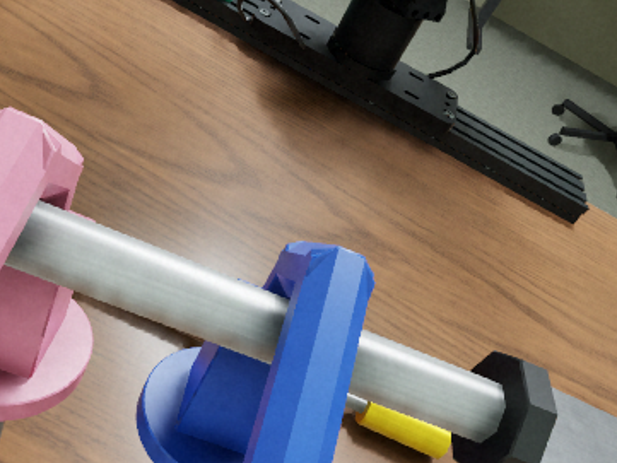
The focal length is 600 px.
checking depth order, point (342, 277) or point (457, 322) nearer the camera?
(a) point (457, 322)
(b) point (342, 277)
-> b
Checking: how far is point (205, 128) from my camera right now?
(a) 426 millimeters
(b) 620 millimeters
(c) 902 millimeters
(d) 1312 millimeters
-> a
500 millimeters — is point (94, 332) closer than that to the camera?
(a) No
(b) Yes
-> b
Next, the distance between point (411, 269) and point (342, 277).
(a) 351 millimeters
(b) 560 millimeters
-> a
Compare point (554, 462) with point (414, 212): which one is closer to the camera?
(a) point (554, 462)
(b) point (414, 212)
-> a
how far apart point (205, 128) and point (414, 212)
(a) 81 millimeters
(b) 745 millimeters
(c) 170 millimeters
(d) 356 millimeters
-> c
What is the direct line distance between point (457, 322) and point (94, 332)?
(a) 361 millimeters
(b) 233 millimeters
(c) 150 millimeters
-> b
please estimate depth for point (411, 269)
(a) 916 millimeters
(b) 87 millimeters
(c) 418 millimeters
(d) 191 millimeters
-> c
